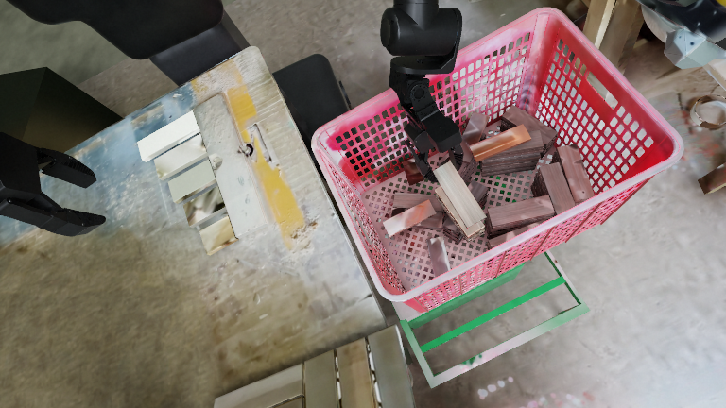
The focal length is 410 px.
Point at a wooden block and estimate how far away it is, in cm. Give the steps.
Pixel: (520, 135)
Edge pixels: (471, 154), (527, 131)
Size in pixels = sqrt((527 - 471)^2 + (154 - 131)^2) = 61 px
Actual size ≈ 14.9 cm
Depth = focal length * actual size / size in pixels = 410 * 14.9 / 61 = 100.1 cm
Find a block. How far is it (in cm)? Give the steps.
Pixel: (198, 208)
Edge pixels: (186, 217), (222, 197)
Size in pixels = sqrt((222 - 186)^2 + (217 - 197)^2) = 41 px
Actual size ≈ 7.5 cm
Depth = focal length * actual size / size in pixels = 410 * 7.5 / 41 = 75.0 cm
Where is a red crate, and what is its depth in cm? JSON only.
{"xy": [658, 155], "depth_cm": 78.5}
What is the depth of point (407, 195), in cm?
118.7
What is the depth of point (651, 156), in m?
0.804
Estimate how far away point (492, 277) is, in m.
1.084
